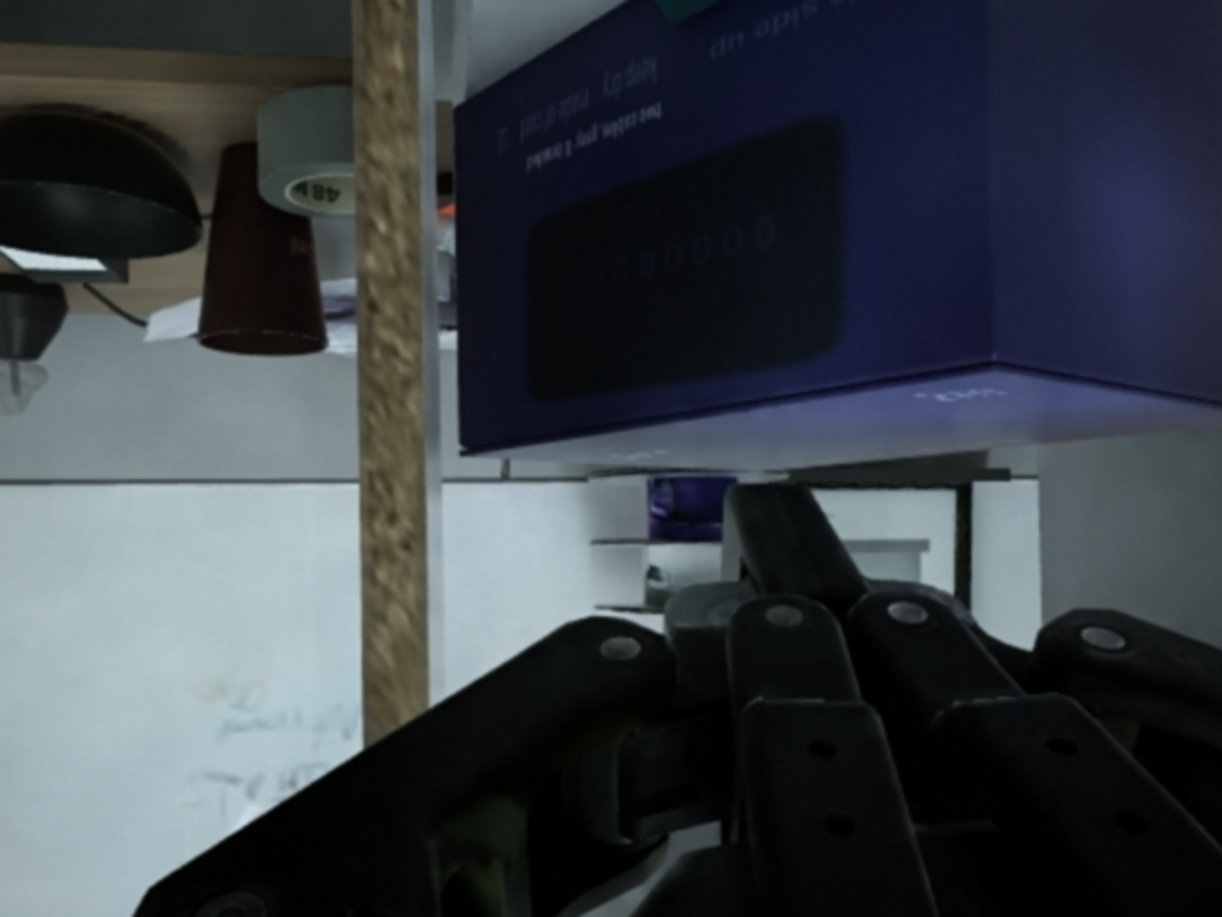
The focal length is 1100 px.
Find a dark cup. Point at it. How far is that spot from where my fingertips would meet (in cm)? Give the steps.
Where the fingertips would meet: at (760, 542), depth ≈ 16.4 cm
Dark cup: at (273, 277), depth ≈ 74.3 cm
Ahead = object depth − fingertip depth = 74.3 − 16.4 = 57.9 cm
Right of the fingertips ≈ -22.9 cm
Down from the fingertips ≈ -18.0 cm
Total distance = √(ahead² + right² + down²) = √(57.9² + (-22.9)² + (-18.0)²) = 64.8 cm
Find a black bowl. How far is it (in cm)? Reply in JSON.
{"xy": [103, 194], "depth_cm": 80.9}
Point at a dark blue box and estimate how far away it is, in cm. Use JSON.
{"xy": [824, 242], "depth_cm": 22.4}
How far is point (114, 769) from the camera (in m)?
1.261
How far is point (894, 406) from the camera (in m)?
0.238
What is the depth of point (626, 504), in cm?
135.8
